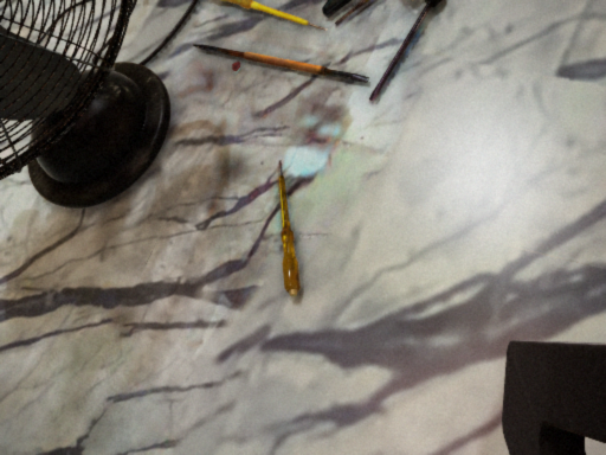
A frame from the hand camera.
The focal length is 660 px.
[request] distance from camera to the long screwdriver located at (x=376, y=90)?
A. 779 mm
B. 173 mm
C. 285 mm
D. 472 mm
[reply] A. 779 mm
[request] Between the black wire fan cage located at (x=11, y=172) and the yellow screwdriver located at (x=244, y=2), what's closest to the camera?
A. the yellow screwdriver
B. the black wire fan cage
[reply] B. the black wire fan cage
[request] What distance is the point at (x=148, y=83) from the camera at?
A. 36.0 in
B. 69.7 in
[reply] A. 36.0 in
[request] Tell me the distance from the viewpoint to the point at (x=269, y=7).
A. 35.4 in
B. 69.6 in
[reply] A. 35.4 in
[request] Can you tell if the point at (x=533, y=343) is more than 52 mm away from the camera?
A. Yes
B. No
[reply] A. Yes
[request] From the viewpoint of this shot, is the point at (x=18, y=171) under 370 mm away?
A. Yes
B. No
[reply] B. No
